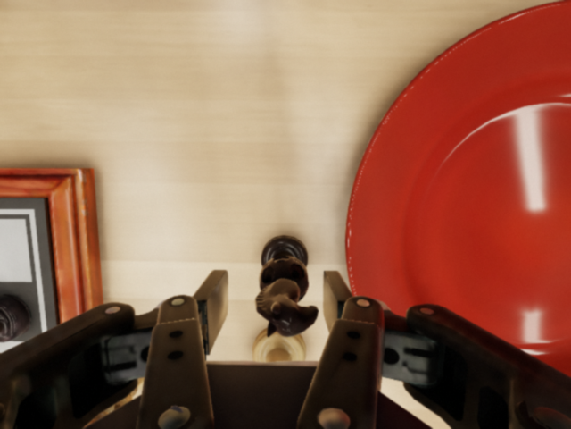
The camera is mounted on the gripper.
Camera-to-surface at (424, 179) range?
20.0 centimetres
Camera-to-surface at (121, 129) range?
20.4 centimetres
Camera-to-surface at (334, 362) range?
6.5 centimetres
Camera-to-surface at (270, 44) range?
19.6 centimetres
Camera-to-surface at (460, 217) range?
20.3 centimetres
